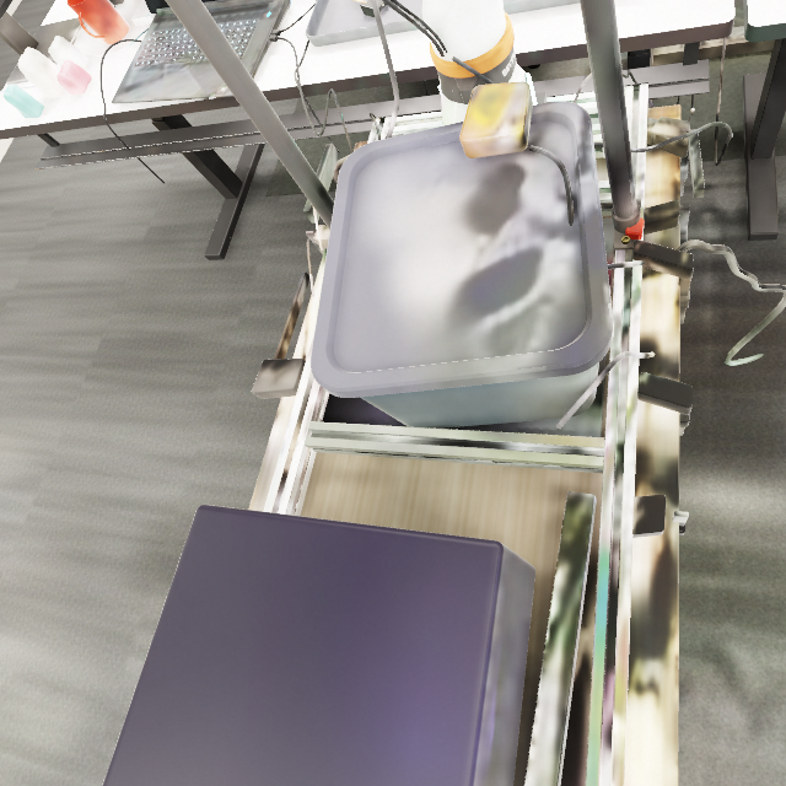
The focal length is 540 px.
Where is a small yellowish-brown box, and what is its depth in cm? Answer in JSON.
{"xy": [495, 111], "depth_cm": 66.0}
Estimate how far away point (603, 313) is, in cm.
54.7
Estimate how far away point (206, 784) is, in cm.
47.3
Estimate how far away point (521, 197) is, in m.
0.650
